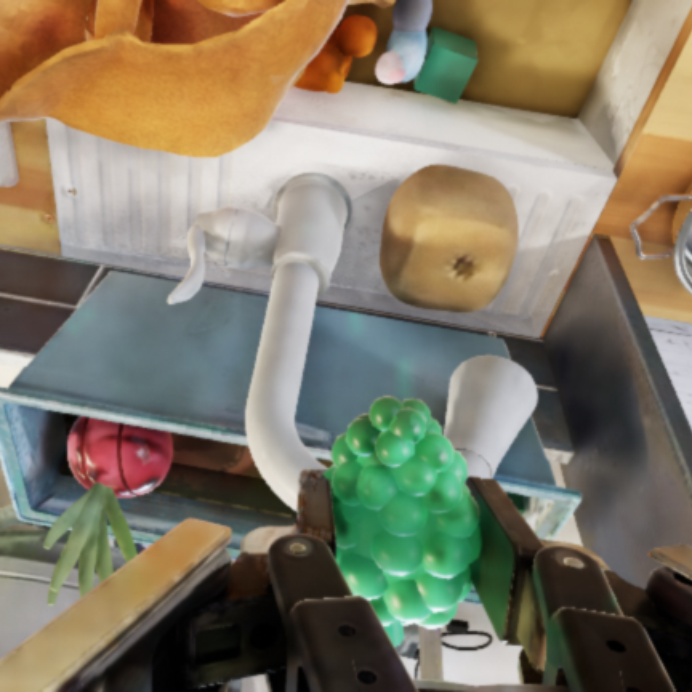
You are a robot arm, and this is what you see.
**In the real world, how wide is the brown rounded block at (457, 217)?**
Somewhere near 7.0 cm.

